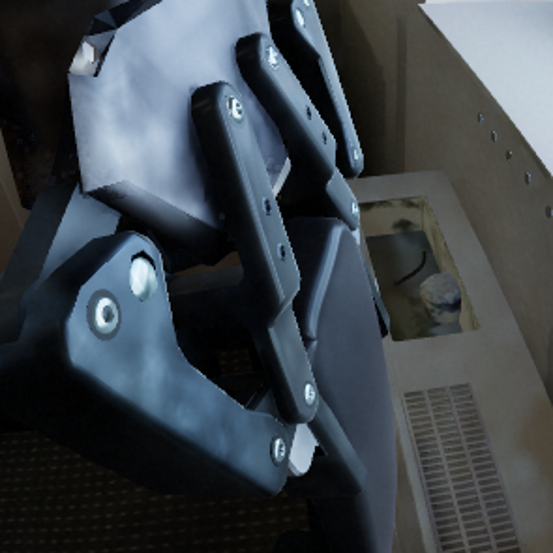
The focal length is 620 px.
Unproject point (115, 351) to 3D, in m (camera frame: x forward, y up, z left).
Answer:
(0.075, -0.009, 0.020)

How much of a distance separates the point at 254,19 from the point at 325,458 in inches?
4.06

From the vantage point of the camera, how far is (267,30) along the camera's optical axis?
5.60 inches

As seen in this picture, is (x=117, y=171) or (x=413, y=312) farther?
(x=413, y=312)

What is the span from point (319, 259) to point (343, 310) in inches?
0.56

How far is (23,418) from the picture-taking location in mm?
87

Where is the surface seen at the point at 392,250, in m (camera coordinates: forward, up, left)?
(0.653, 0.028, -0.123)

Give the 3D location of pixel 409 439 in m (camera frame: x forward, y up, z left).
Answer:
(0.424, -0.116, -0.094)

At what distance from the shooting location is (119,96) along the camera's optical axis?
0.289 feet

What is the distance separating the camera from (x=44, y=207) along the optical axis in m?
0.088

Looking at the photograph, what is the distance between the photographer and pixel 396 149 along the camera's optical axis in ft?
3.129

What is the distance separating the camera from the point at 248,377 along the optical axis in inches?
5.00

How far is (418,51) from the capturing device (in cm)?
70.4

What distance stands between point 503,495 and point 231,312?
1.106ft

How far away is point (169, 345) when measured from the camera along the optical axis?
0.085 metres

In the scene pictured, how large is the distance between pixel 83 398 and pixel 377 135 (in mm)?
1107

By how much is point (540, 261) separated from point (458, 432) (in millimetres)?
138

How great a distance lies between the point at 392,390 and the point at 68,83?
0.410m

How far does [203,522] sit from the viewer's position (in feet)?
3.311
